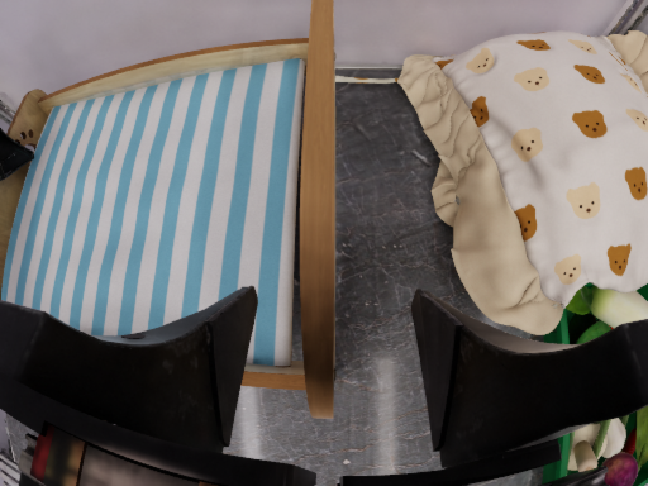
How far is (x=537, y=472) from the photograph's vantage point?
28.2 cm

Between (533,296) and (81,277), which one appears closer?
(533,296)

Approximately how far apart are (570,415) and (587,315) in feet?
1.430

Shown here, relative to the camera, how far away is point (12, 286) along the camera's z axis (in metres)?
0.271

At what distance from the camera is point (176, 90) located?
1.120 feet

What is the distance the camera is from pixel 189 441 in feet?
0.249

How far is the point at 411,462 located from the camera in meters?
0.303

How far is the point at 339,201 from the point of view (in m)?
0.390

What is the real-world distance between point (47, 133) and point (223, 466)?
1.816 feet

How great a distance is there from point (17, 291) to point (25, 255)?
51 millimetres

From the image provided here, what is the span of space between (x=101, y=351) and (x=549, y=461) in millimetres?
107

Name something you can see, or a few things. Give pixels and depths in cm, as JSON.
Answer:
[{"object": "white bear print pillow", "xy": [532, 170], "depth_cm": 26.6}]

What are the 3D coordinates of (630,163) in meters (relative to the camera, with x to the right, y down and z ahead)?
(0.320, -0.083, 0.210)

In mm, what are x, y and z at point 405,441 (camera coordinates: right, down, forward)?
(96, 233, 312)

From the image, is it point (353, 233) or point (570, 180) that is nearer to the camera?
point (570, 180)

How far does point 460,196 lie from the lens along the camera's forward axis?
1.169 feet

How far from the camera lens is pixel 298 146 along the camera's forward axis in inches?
11.77

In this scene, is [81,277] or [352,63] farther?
[352,63]
